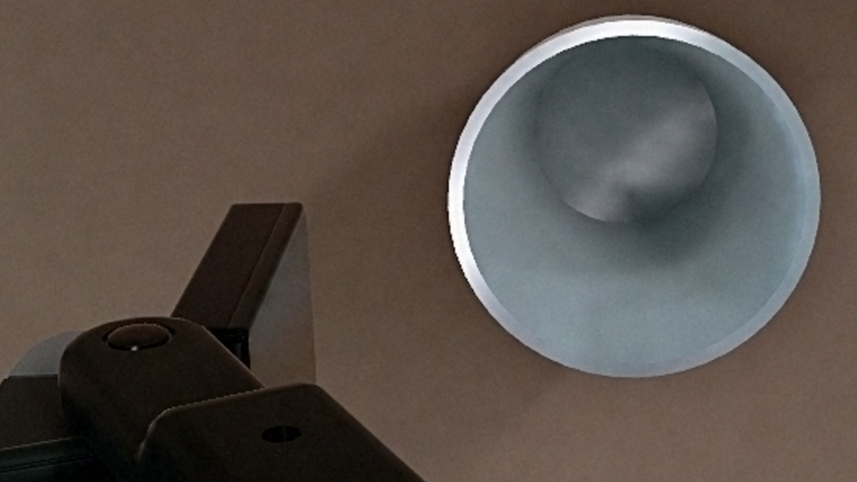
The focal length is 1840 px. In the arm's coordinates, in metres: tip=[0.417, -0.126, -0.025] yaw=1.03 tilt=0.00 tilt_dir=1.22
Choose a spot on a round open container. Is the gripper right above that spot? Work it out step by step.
Round open container: pixel (568, 210)
Where the gripper would land: (621, 112)
Gap right in the picture ≈ -0.007 m
Gap up in the picture ≈ -0.014 m
Picture right, in the arm's axes = (cos(yaw), sin(yaw)) = (cos(1.03), sin(1.03)) = (0.515, 0.857)
Picture up, in the arm's axes = (-sin(yaw), cos(yaw)) = (-0.857, 0.515)
Move = gap right * picture right + gap up * picture up = -0.007 * (0.515, 0.857) + (-0.014) * (-0.857, 0.515) = (0.008, -0.013) m
Goal = tip + move = (0.417, -0.126) + (0.008, -0.013) = (0.425, -0.139) m
Distance to move = sqrt(0.008^2 + (-0.013)^2) = 0.015 m
Lined up (within 0.02 m)? 0.015 < 0.02, so yes
